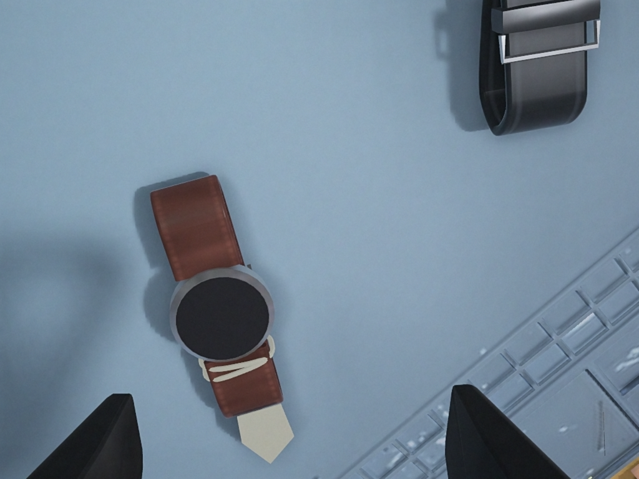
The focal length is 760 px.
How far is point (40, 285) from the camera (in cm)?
20.7
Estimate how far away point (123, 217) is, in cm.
20.3
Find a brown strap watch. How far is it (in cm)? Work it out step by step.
Position in the image: (240, 315)
Edges: (171, 330), (274, 313)
Span in pixels = sqrt((274 - 171)**2 + (330 - 313)**2) = 104 px
Actual span ~ 2.7 cm
Depth = focal length * actual span / span in pixels = 760 * 2.7 / 104 = 19.7 cm
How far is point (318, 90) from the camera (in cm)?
20.0
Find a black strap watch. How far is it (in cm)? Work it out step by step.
Position in the image: (521, 80)
Edges: (478, 68), (587, 68)
Span in pixels = 587 - 478 = 109 px
Actual span ~ 2.8 cm
Depth = focal length * actual span / span in pixels = 760 * 2.8 / 109 = 19.5 cm
